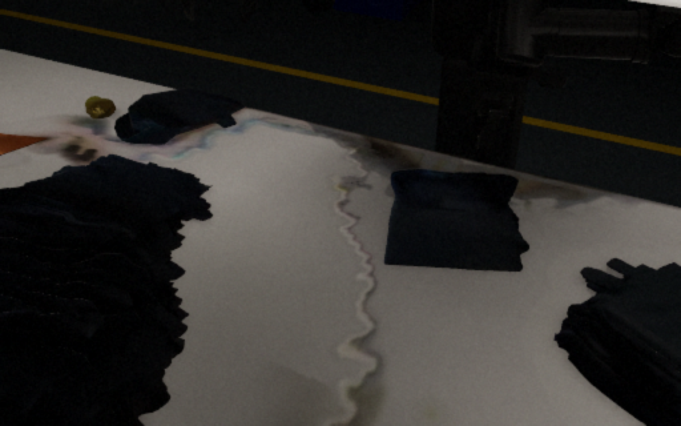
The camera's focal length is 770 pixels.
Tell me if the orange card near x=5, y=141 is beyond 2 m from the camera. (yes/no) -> no
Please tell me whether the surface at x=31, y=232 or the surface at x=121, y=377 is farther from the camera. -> surface at x=31, y=232
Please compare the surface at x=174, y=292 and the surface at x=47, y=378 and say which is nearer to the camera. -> surface at x=47, y=378
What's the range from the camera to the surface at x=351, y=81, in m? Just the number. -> 3.395
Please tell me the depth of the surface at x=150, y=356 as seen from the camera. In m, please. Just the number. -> 1.126
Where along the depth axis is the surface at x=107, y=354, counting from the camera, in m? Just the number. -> 1.094
